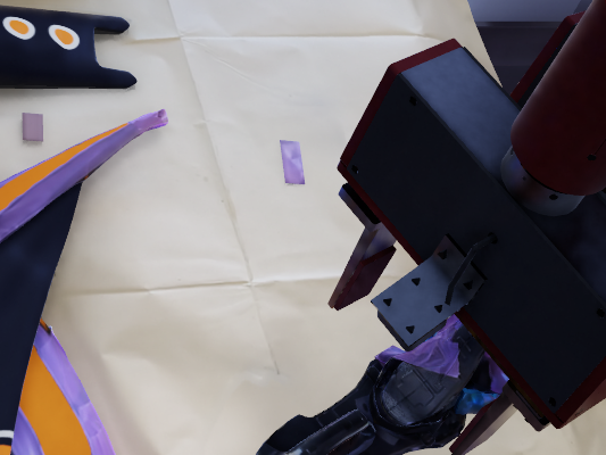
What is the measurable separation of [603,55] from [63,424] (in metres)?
0.45

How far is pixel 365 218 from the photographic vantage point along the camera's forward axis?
2.314ft

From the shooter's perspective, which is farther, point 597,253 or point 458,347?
point 458,347

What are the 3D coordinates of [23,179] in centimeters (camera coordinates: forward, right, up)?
(95.6, -17.9, 3.1)

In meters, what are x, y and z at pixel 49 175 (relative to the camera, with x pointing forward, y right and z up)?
(0.959, -0.162, 0.033)

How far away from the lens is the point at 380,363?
0.78 m

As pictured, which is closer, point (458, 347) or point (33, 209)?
point (458, 347)

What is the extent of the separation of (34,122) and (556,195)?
1.623 feet

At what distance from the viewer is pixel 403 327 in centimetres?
65.9

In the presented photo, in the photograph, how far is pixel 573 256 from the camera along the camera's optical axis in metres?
0.62

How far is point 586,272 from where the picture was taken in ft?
2.01

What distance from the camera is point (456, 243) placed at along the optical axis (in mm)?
658

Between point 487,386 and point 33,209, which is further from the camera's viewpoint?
point 33,209

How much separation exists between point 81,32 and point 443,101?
1.554 feet

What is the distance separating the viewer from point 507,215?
62.8 centimetres

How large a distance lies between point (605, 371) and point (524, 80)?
19.6 cm

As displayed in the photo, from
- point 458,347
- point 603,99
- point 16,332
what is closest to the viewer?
point 603,99

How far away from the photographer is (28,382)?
2.921ft

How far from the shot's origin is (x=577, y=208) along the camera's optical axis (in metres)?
0.63

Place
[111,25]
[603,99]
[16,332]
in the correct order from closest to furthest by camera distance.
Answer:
[603,99] → [16,332] → [111,25]

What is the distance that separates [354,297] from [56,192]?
271 mm

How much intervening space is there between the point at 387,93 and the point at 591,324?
0.14m

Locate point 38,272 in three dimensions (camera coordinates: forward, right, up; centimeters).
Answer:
(92.6, -16.4, -2.8)
